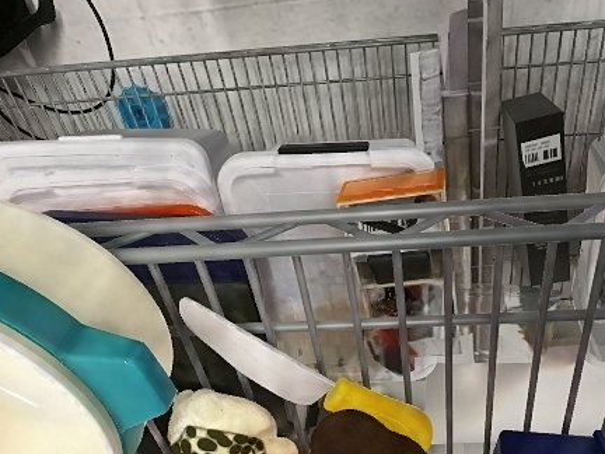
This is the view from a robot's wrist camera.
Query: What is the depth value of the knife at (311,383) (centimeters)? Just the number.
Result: 20.3
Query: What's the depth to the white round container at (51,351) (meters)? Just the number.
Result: 0.148
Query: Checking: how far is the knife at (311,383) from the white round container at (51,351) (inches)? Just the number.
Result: 4.0
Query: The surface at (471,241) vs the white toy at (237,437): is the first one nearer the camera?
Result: yes
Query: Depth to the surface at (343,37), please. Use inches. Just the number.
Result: 32.9
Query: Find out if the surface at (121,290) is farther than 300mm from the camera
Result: no
